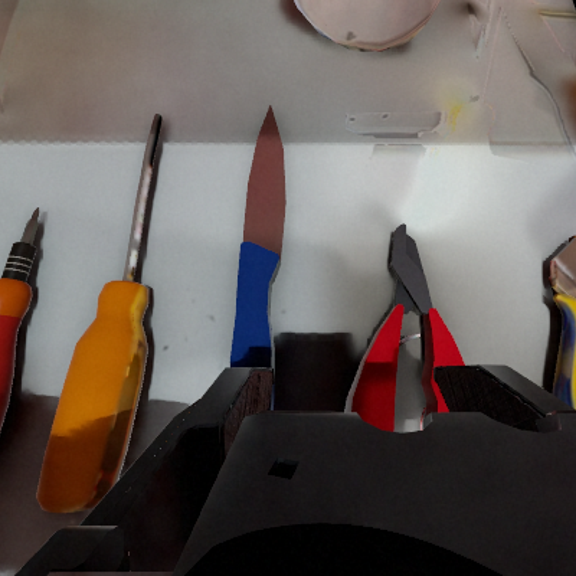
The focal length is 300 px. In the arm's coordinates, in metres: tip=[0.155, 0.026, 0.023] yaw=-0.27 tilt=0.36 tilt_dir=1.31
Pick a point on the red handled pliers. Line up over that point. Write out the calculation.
Red handled pliers: at (375, 389)
Spot straight below the gripper: (342, 376)
Gap right in the image ≈ 0.013 m
Gap up in the image ≈ -0.004 m
Image right, in the arm's axes = (cos(yaw), sin(yaw)) = (cos(-0.27), sin(-0.27)) = (0.964, -0.267)
Image up, in the arm's axes = (-sin(yaw), cos(yaw)) = (0.267, 0.964)
Move = gap right × image right + gap up × image up = 0.013 × (0.964, -0.267) + (-0.004) × (0.267, 0.964) = (0.011, -0.007) m
New position = tip + move = (0.155, 0.026) + (0.011, -0.007) = (0.166, 0.019) m
Length of the move = √(0.011² + (-0.007)²) = 0.013 m
Lined up to begin with (within 0.02 m)? 0.013 < 0.02, so yes
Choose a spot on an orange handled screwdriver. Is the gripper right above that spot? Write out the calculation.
Orange handled screwdriver: at (100, 421)
Spot straight below the gripper: (342, 376)
Gap right in the image ≈ -0.097 m
Gap up in the image ≈ -0.016 m
Image right, in the arm's axes = (cos(yaw), sin(yaw)) = (cos(-0.27), sin(-0.27)) = (0.964, -0.267)
Image up, in the arm's axes = (-sin(yaw), cos(yaw)) = (0.267, 0.964)
Move = gap right × image right + gap up × image up = -0.097 × (0.964, -0.267) + (-0.016) × (0.267, 0.964) = (-0.098, 0.010) m
New position = tip + move = (0.155, 0.026) + (-0.098, 0.010) = (0.057, 0.036) m
Length of the move = √((-0.098)² + 0.010²) = 0.099 m
Lined up (within 0.02 m)? 0.099 ≥ 0.02, so no
